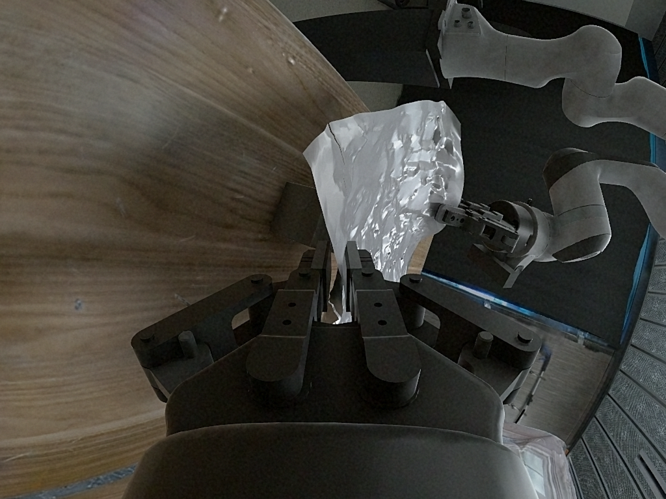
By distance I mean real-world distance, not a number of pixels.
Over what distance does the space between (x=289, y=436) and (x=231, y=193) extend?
0.760 ft

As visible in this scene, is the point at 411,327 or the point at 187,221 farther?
the point at 187,221

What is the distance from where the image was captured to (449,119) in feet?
0.931

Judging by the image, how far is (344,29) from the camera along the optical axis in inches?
22.69

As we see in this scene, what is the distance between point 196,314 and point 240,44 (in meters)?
0.207

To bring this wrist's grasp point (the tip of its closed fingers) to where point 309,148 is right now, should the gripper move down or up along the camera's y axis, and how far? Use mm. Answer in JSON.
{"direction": "up", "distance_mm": 47}

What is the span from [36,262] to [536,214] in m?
0.540

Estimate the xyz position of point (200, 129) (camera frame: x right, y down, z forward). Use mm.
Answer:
(-97, -88, 186)

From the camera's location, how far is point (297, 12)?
1.101 m

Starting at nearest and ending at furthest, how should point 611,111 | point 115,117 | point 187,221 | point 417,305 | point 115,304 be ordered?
point 417,305 < point 115,117 < point 115,304 < point 187,221 < point 611,111

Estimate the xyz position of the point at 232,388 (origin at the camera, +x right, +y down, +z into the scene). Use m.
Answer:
(-0.024, 0.033, 0.061)

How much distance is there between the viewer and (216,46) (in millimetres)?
166

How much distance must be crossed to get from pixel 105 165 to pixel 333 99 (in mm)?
247

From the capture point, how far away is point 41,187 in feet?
0.340

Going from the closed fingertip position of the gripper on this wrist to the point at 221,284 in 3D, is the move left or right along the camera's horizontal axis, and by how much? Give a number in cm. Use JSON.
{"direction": "left", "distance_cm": 10.5}

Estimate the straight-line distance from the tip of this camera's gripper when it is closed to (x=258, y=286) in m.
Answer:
0.057

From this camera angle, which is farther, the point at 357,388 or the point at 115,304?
the point at 115,304

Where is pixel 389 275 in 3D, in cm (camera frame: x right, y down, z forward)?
(5.6, 2.6, 28.6)

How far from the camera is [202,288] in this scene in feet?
0.775

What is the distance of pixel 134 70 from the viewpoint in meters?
0.127

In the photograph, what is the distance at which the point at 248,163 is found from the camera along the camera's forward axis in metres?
0.236

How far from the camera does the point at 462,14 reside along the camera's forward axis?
17.16 inches

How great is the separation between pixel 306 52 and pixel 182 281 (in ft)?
0.790

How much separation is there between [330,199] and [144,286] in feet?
0.537

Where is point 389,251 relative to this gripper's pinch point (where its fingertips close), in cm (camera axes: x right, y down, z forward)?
(5.2, -0.5, 11.9)

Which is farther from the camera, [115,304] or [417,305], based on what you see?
[115,304]

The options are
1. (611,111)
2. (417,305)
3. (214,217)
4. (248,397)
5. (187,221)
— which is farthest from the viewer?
(611,111)
